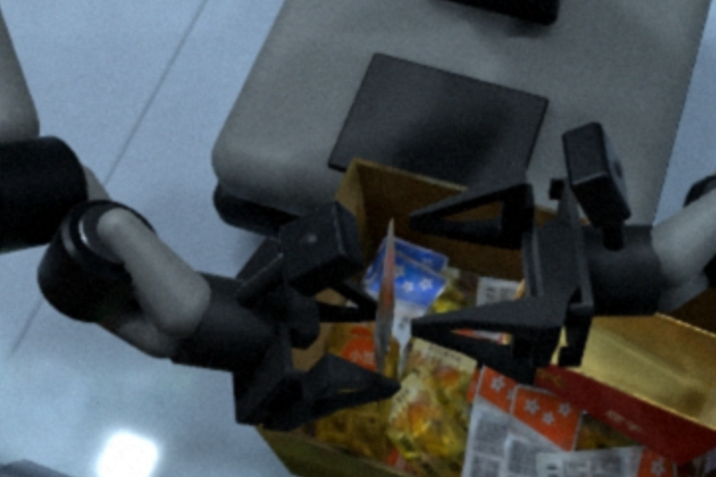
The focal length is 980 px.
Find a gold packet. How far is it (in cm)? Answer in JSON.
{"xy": [430, 436], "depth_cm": 85.5}
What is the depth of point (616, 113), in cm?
103.6
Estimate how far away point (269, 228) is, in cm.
110.9
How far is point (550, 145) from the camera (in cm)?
102.3
